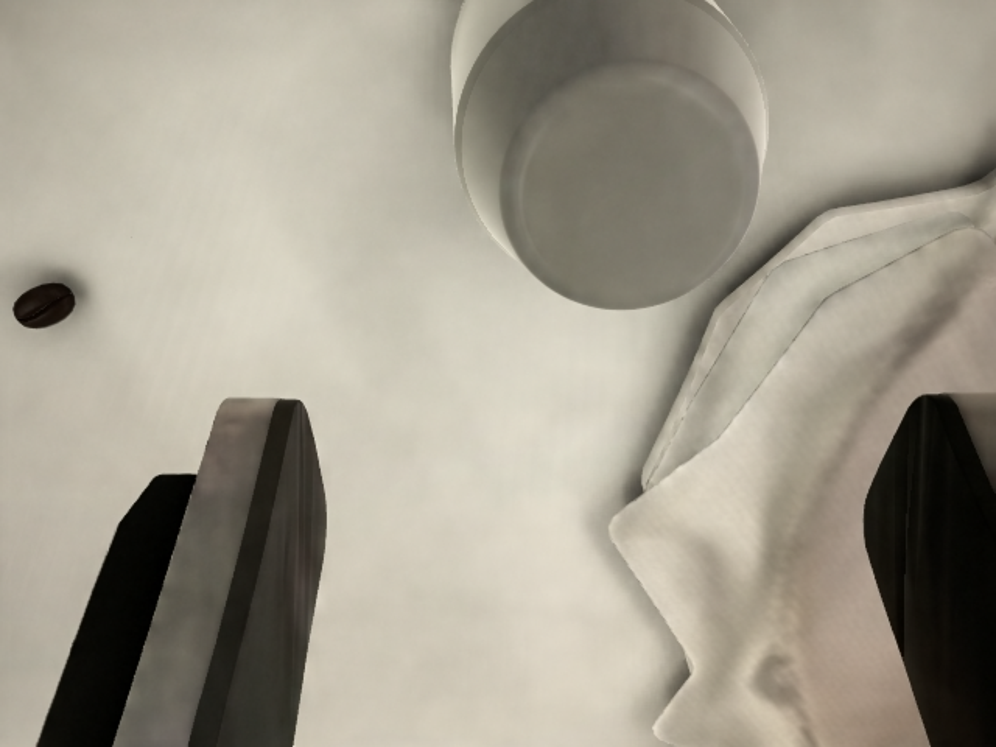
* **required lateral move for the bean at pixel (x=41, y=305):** left
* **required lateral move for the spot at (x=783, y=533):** right
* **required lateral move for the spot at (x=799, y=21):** right
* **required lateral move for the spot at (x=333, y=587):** left
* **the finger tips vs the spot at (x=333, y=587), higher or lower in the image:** higher
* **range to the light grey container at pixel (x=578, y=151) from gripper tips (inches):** 1.1
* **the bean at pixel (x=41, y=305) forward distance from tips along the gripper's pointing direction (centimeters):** 7.2
